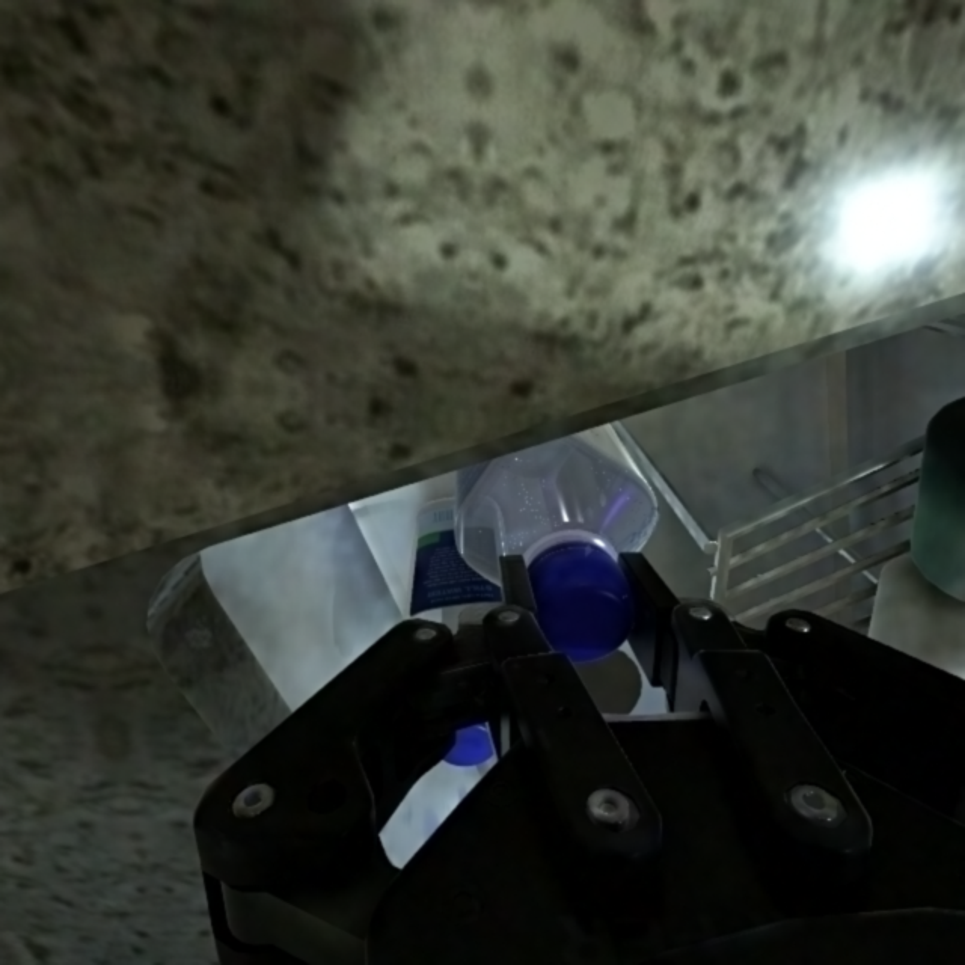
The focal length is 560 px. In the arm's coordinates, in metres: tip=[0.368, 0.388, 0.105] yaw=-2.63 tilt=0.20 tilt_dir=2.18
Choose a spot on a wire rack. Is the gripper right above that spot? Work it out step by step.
Wire rack: at (855, 472)
Going straight down, the gripper lands at: (518, 416)
Offset right in the picture: about 0.101 m
Offset up in the picture: about 0.021 m (measured parallel to the ground, though from here the point appears below the landing spot)
Picture right, in the arm's axes = (cos(yaw), sin(yaw)) = (cos(-2.63), sin(-2.63)) = (-0.872, -0.490)
Picture up, in the arm's axes = (-sin(yaw), cos(yaw)) = (0.490, -0.872)
Move = offset right * picture right + offset up * picture up = 0.101 * (-0.872, -0.490) + 0.021 * (0.490, -0.872) = (-0.078, -0.068) m
New position = tip + move = (0.368, 0.388) + (-0.078, -0.068) = (0.290, 0.320) m
Distance to move = sqrt((-0.078)^2 + (-0.068)^2) = 0.103 m
Lined up (within 0.02 m)? 0.103 >= 0.02, so no
